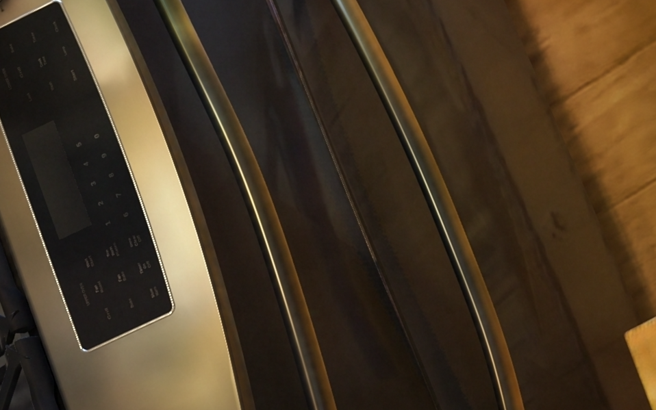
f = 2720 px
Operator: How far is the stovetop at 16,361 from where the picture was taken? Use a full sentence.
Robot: From the lens, the stovetop at 16,361 is about 7.4 ft away.
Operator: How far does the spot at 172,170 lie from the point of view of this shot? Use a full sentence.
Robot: The distance between the camera and the spot at 172,170 comes out to 7.4 ft.
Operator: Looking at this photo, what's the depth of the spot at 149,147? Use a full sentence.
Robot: The distance from the camera to the spot at 149,147 is 7.4 ft.
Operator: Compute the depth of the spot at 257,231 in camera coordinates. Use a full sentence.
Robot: Measured from the camera, the spot at 257,231 is 7.7 ft away.
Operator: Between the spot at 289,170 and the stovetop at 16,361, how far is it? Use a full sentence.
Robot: The straight-line distance between the stovetop at 16,361 and the spot at 289,170 is 1.3 ft.
